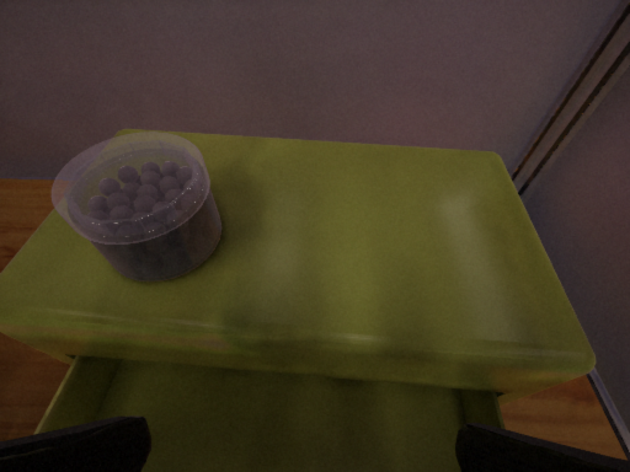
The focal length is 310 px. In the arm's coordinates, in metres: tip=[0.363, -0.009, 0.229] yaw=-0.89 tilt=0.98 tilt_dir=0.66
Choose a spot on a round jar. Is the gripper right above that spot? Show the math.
Round jar: pixel (164, 259)
Going straight down, the gripper lands at: (304, 451)
Error right in the picture ≈ -0.062 m
Error up in the picture ≈ 0.063 m
Picture right, in the arm's axes = (cos(yaw), sin(yaw)) = (cos(-0.89), sin(-0.89)) = (0.629, -0.777)
Picture up, in the arm's axes = (-sin(yaw), cos(yaw)) = (0.777, 0.629)
Move = error right × picture right + error up × picture up = -0.062 × (0.629, -0.777) + 0.063 × (0.777, 0.629) = (0.010, 0.088) m
New position = tip + move = (0.363, -0.009) + (0.010, 0.088) = (0.373, 0.079) m
Distance to move = √(0.010² + 0.088²) = 0.089 m
Lined up (within 0.02 m)? 0.089 ≥ 0.02, so no
